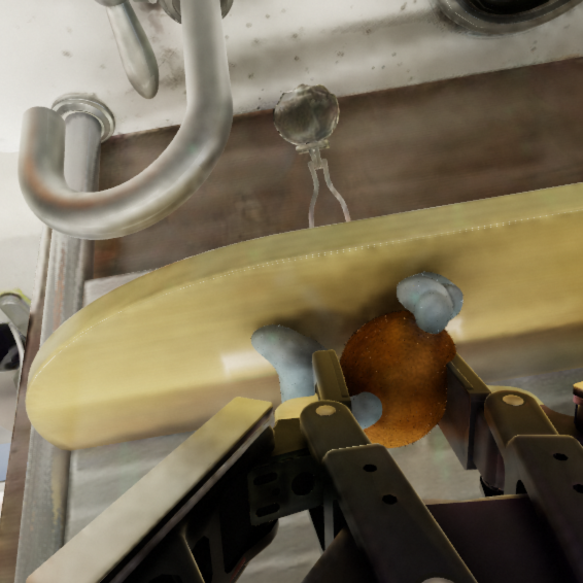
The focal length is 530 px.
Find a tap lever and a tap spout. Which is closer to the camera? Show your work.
Tap lever: at (135, 39), depth ~ 28.3 cm
Tap spout: at (53, 195), depth ~ 20.6 cm
Depths: 20.6 < 28.3
Closer to the camera: tap spout
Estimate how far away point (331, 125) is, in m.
0.311
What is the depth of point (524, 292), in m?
0.176
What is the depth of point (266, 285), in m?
0.150
